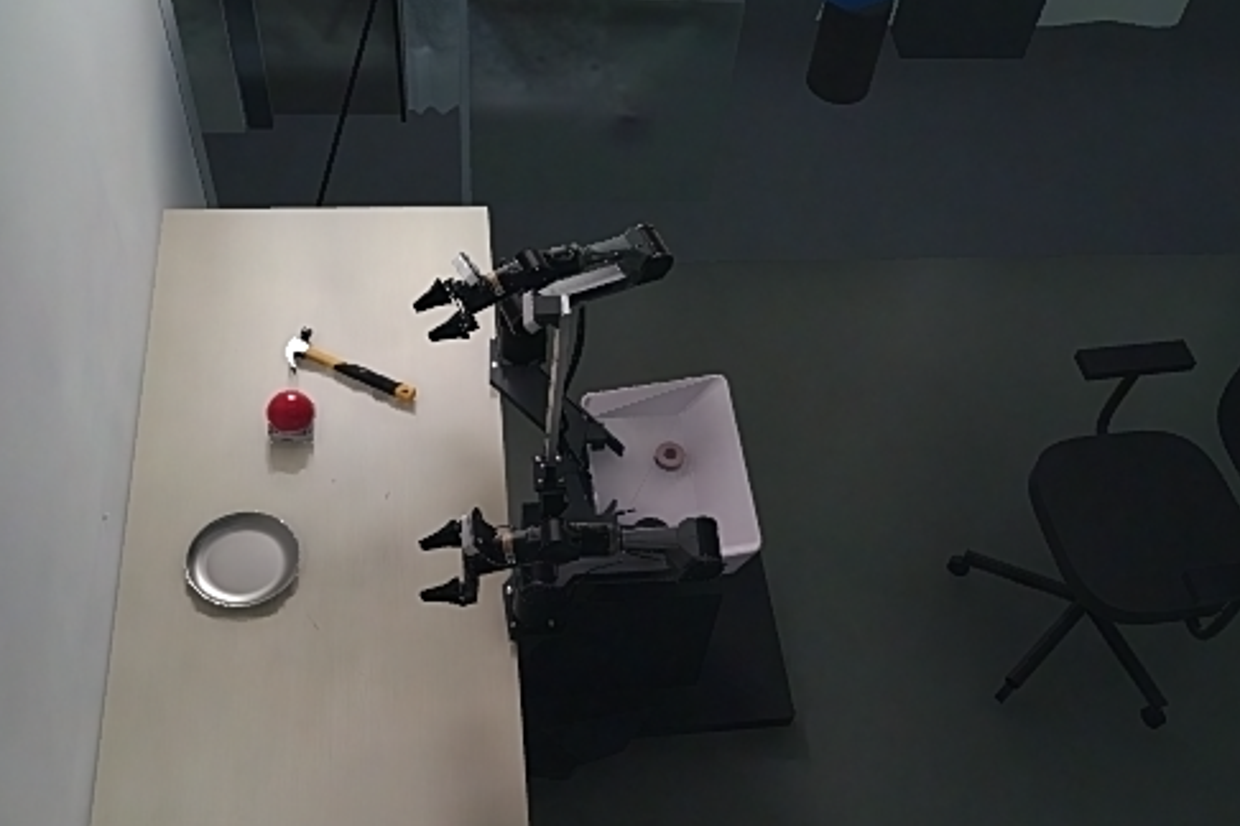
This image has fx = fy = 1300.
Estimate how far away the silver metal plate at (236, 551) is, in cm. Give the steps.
Real span ≈ 20.3 cm
Edges: (186, 559), (301, 559)
Apparent span = 301 - 186 = 115 px
Distance from the camera = focal length · real span / apparent span = 1300 · 20.3 / 115 = 229.5 cm
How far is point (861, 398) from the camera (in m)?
3.682
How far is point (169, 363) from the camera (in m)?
2.592
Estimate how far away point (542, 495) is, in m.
2.496
